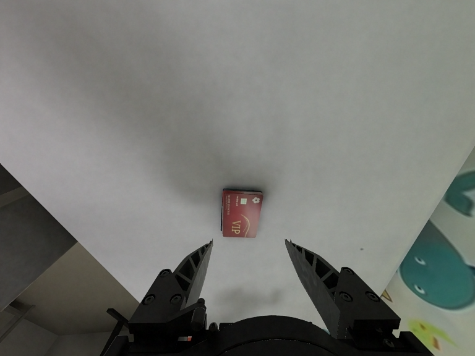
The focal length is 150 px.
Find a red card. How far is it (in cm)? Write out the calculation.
Pixel: (242, 208)
Edge pixels: (223, 214), (259, 216)
Apparent size = √((259 - 223)² + (216 - 214)²) = 36 px
Physical size ≈ 5.4 cm
Depth = focal length × physical size / apparent size = 150 × 5.4 / 36 = 22.5 cm
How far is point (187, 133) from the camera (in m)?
0.173
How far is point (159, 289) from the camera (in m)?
0.086
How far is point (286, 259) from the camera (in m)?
0.290
